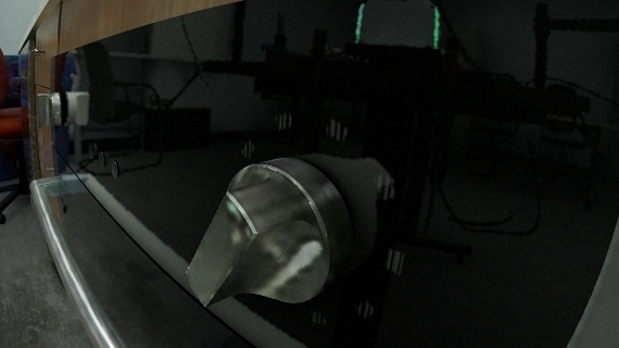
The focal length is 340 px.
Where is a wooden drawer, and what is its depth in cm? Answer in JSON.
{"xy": [47, 51], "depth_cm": 54.7}
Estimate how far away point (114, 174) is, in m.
0.190
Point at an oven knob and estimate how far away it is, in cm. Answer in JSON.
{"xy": [308, 250], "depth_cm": 7.4}
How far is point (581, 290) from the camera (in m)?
0.045
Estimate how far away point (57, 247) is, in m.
0.210
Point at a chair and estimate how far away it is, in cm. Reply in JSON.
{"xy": [7, 122], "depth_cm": 121.5}
